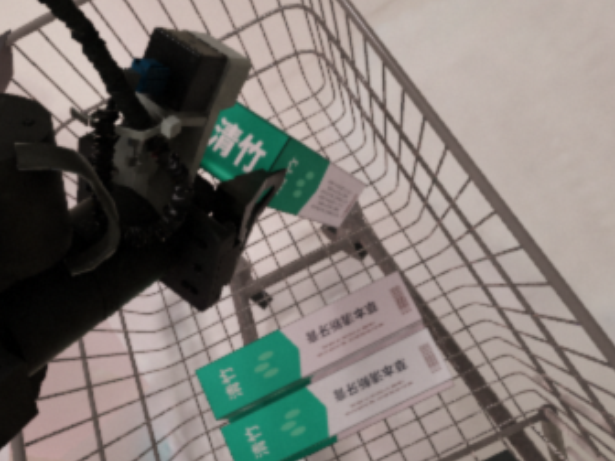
Range to the point at (119, 187)?
Answer: ~15.2 inches.
closer to camera: the point at (224, 183) or the point at (398, 282)?
Answer: The point at (224, 183).
The box at (304, 355) — depth?
Answer: ~27.5 inches.
Need to know the nearer one: the point at (288, 412) or the point at (471, 163).
Answer: The point at (471, 163).
Compute the depth of the point at (387, 284) in camera coordinates.
Answer: ~27.6 inches.
Depth estimate for the point at (21, 266), please.
Answer: ~12.0 inches.
What's the spatial distance between the box at (304, 355) and the point at (387, 284)?
Answer: ~4.1 inches.
